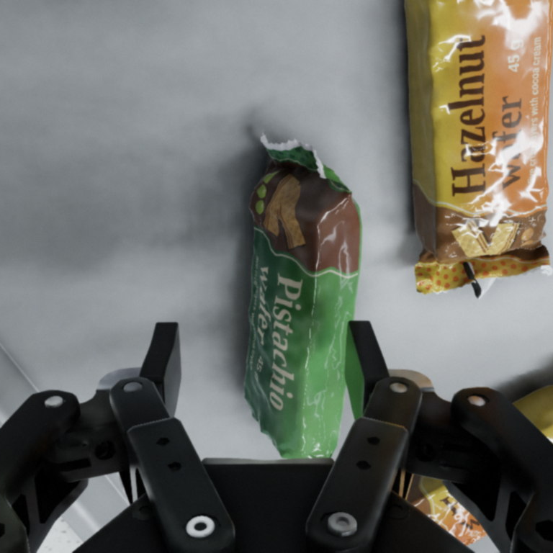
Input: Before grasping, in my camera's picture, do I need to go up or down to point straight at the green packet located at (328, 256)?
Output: up
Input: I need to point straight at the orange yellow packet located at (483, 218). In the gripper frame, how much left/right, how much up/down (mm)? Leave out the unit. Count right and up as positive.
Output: [+75, +37]
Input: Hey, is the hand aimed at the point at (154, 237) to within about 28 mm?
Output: No.
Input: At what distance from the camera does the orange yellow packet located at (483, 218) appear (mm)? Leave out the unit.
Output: 225
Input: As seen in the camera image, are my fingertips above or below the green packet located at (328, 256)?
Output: Below.
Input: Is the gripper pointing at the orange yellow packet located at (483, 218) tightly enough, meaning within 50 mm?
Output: No.
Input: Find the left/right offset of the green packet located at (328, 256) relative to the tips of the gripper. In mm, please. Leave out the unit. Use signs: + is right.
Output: +21
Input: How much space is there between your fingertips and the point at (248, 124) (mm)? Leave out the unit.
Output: 80
